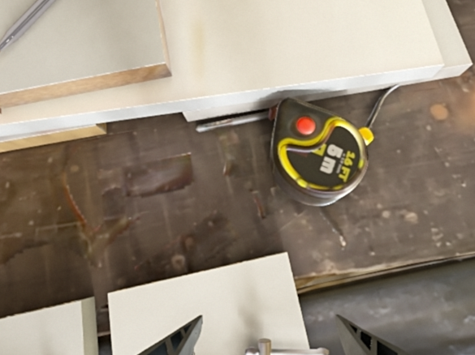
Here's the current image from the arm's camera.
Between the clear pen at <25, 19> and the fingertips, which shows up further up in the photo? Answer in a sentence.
The clear pen at <25, 19> is further up in the photo.
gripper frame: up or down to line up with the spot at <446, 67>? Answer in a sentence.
To aim directly at the spot at <446, 67>, the end effector must shift, in its own frame, up.
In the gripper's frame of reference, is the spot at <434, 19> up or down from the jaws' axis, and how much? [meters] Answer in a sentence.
The up/down move of the end effector in its own frame that lines it up with the spot at <434, 19> is 0.179 m up.
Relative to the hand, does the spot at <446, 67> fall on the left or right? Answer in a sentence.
Relative to my fingers, the spot at <446, 67> is on my right.
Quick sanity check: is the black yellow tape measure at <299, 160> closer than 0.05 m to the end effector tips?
no
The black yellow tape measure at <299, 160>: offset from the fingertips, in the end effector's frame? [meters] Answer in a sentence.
In the end effector's own frame, reaching the black yellow tape measure at <299, 160> takes a move of 0.023 m to the right, 0.067 m up and 0.075 m forward.
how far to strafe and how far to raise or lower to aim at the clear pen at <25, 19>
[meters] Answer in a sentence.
In the wrist camera view, aligning the jaws with the clear pen takes a move of 0.167 m to the left and 0.164 m up.
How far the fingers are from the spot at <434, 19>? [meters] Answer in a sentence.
The distance separating the spot at <434, 19> from the fingertips is 0.273 m.
